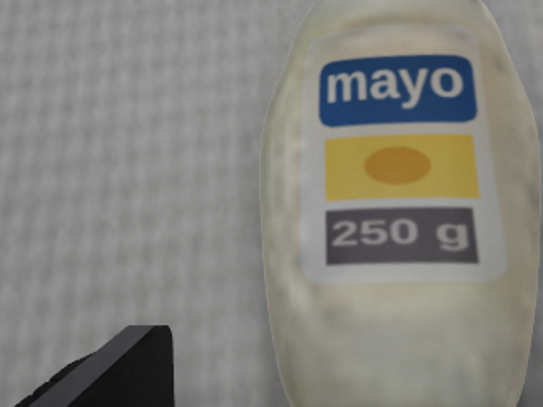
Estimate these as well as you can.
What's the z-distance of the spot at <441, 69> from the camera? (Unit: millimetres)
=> Depth: 124 mm.
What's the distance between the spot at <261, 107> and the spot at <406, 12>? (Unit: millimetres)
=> Roughly 65 mm.
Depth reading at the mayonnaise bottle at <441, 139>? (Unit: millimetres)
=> It's about 119 mm away.
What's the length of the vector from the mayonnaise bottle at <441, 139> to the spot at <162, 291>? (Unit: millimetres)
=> Just about 98 mm.
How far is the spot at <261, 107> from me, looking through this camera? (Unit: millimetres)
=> Around 180 mm.
